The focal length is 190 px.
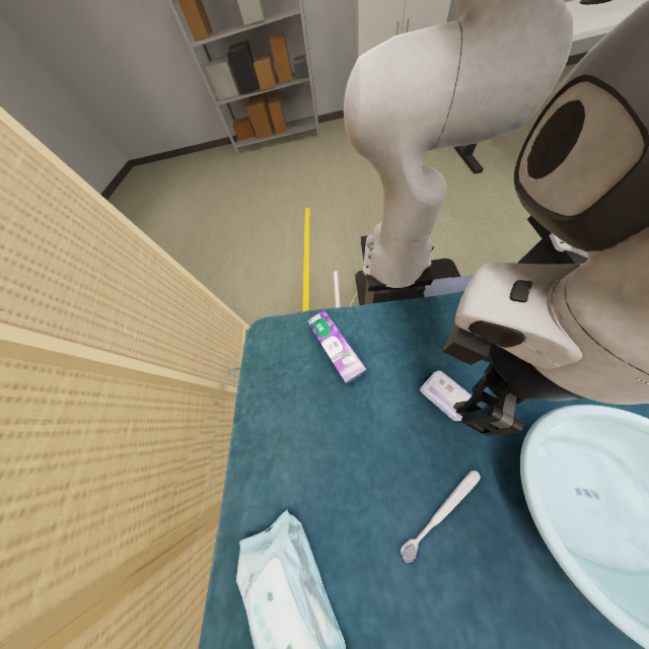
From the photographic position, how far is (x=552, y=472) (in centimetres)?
32.8

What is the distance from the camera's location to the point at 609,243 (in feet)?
0.317

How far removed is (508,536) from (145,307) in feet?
3.594

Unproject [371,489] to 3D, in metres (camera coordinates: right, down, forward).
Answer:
(0.088, 0.307, 0.358)

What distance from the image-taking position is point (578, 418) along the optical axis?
304 millimetres

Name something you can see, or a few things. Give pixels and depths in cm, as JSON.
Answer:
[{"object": "toothbrush", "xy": [467, 482], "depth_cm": 33.6}, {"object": "wet wipes package", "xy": [272, 604], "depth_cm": 27.6}, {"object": "purple toothpaste box", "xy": [333, 342], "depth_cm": 45.4}]

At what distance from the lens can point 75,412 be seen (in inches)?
18.43

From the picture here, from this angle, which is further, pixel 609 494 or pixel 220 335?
pixel 220 335

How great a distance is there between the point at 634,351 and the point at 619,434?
0.414 m

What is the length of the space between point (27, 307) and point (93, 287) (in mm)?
143

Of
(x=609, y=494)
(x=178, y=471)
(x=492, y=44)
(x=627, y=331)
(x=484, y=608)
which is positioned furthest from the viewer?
(x=178, y=471)

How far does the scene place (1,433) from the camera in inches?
14.34

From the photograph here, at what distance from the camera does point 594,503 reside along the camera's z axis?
30.5cm

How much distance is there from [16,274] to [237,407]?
0.565m

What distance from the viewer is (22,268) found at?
43.4cm

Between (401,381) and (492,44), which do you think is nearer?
(492,44)

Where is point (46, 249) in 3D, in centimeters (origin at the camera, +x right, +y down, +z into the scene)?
(-68.8, -18.4, 47.4)

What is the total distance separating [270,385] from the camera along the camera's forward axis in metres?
0.473
